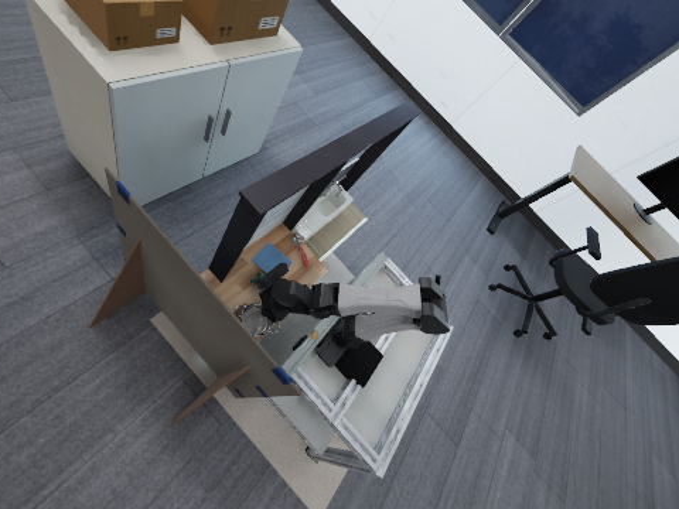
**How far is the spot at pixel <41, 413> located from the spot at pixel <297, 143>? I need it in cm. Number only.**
193

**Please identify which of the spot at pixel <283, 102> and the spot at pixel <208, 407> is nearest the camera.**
spot at pixel <208, 407>

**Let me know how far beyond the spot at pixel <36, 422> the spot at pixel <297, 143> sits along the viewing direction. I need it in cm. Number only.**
125

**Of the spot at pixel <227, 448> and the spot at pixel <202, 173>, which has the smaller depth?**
spot at pixel <227, 448>

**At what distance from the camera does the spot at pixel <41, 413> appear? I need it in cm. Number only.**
87

